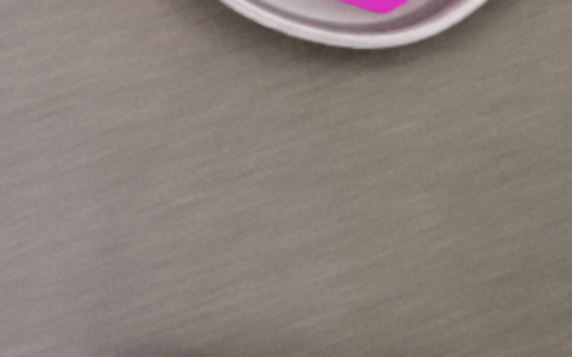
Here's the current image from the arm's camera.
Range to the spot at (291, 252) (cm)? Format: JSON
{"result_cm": 30.4}
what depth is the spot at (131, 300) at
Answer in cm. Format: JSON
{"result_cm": 29.8}
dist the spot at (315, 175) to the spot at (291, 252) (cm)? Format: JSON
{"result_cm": 2.6}
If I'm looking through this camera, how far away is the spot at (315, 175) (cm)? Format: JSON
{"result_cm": 30.5}
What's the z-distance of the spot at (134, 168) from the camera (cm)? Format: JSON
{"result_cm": 29.8}
